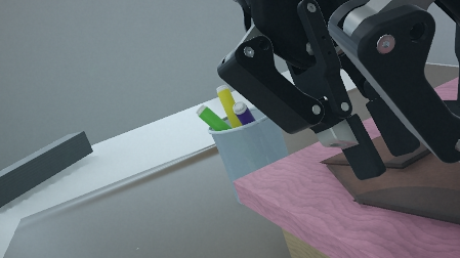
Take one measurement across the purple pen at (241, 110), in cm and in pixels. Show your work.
Real span ≈ 2.9 cm
Edge pixels: (235, 102), (249, 122)
Span in pixels = √((249 - 235)² + (122 - 102)²) = 24 px
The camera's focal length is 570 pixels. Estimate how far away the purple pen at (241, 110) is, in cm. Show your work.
Depth = focal length · real span / span in pixels = 570 · 2.9 / 24 = 68.9 cm
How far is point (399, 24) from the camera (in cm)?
15.6
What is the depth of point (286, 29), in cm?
30.7
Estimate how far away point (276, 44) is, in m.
0.321
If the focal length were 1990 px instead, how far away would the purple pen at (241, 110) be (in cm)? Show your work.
Depth = focal length · real span / span in pixels = 1990 · 2.9 / 24 = 240.5 cm
